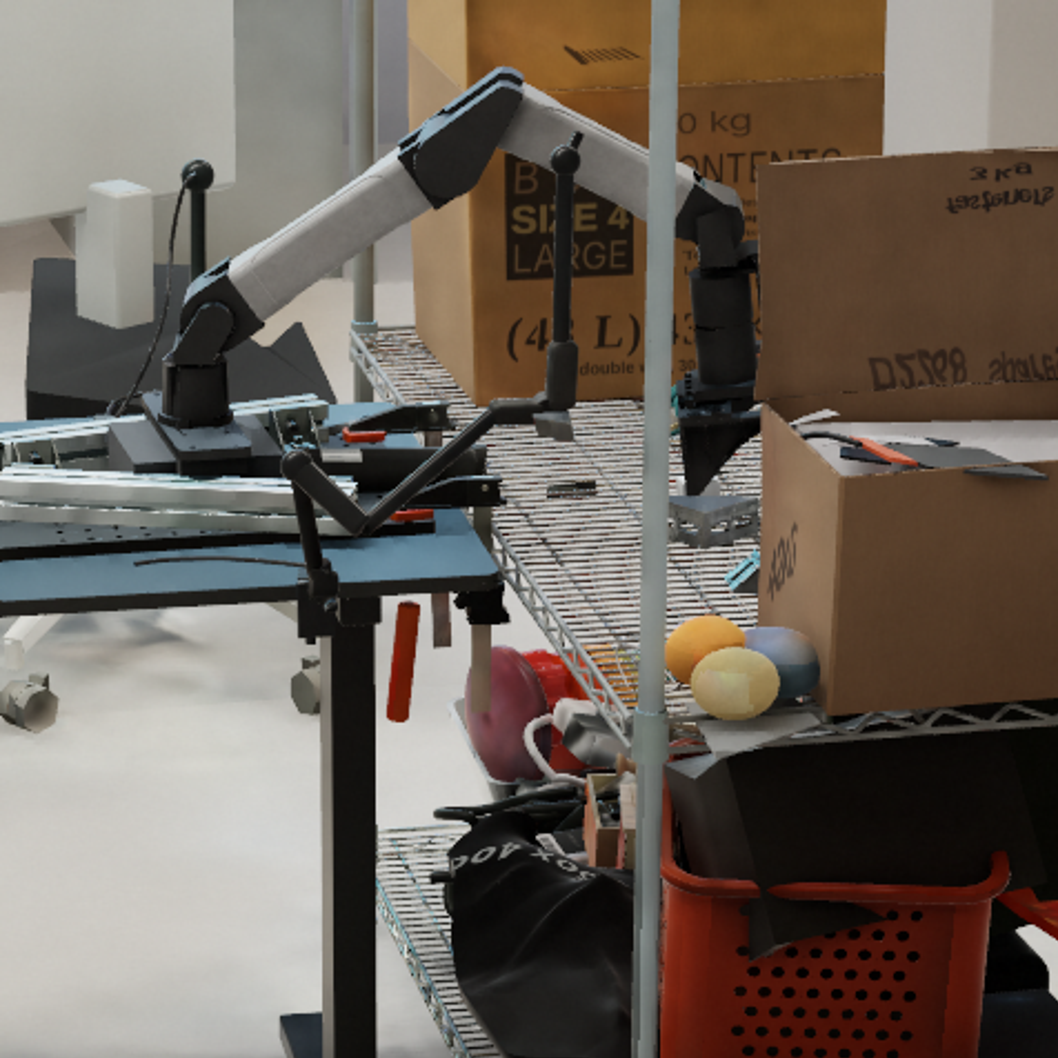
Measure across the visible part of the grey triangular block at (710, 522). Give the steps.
Physical size ≈ 8.3 cm
Endpoints: (674, 522), (757, 522)
Size in pixels = 757 − 674 = 83 px
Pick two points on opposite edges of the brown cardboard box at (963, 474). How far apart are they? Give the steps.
Physical size ≈ 50.1 cm
Endpoints: (958, 151), (968, 704)
Size in pixels = √((968 − 958)² + (704 − 151)²) = 553 px
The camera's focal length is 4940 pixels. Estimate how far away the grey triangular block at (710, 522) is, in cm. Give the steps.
Depth = focal length × physical size / size in pixels = 4940 × 8.3 / 83 = 494.0 cm
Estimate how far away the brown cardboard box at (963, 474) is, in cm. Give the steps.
Depth = focal length × physical size / size in pixels = 4940 × 50.1 / 553 = 447.5 cm
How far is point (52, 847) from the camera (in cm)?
582.2
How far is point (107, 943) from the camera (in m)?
5.543
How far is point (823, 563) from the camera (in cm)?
421.3
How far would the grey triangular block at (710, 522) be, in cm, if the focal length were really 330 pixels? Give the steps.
Depth = focal length × physical size / size in pixels = 330 × 8.3 / 83 = 33.0 cm
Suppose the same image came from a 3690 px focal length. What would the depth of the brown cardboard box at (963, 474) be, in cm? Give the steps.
Depth = focal length × physical size / size in pixels = 3690 × 50.1 / 553 = 334.3 cm
